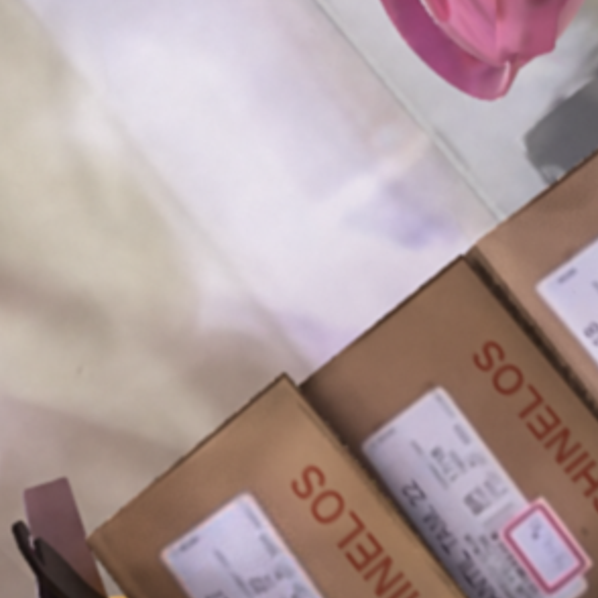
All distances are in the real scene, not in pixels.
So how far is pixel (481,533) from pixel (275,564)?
~53 millimeters

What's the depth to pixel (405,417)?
~270 millimeters

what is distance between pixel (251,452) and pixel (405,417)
~41 millimeters

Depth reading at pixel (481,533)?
~265 millimeters

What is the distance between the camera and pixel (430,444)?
~269 millimeters

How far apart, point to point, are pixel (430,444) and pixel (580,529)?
~44 millimeters

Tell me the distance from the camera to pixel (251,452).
~264 millimeters

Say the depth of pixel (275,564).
~259 millimeters

